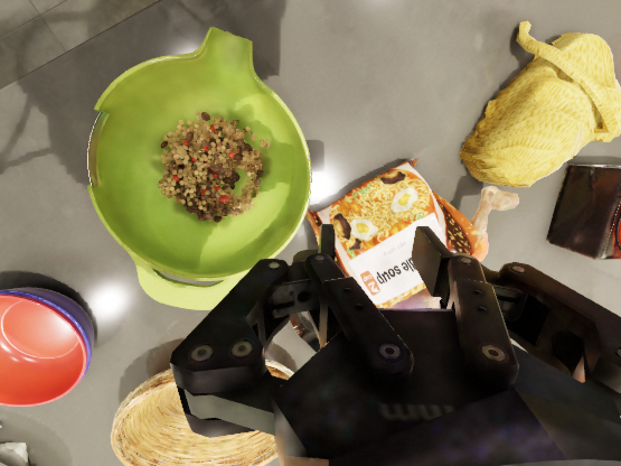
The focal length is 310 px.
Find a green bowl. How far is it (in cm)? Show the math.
Location: (148, 117)
Opposite edges: (105, 226), (295, 118)
Span in pixels = sqrt((295 - 105)^2 + (226 - 118)^2) = 219 px
True span ≈ 19.3 cm
Depth = focal length * true span / span in pixels = 310 * 19.3 / 219 = 27.3 cm
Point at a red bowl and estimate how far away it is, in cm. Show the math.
Location: (8, 336)
Opposite edges: (9, 294), (9, 406)
Span in pixels = 406 - 294 = 112 px
True span ≈ 12.3 cm
Depth = focal length * true span / span in pixels = 310 * 12.3 / 112 = 34.0 cm
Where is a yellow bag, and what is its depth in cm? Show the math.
Location: (529, 139)
Opposite edges: (520, 186), (591, 33)
Span in pixels = sqrt((591 - 520)^2 + (186 - 33)^2) = 169 px
True span ≈ 17.3 cm
Depth = focal length * true span / span in pixels = 310 * 17.3 / 169 = 31.7 cm
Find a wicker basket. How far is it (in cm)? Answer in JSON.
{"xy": [177, 445], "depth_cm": 41.4}
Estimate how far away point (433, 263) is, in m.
0.143
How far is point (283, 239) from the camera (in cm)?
30.6
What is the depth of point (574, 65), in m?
0.309
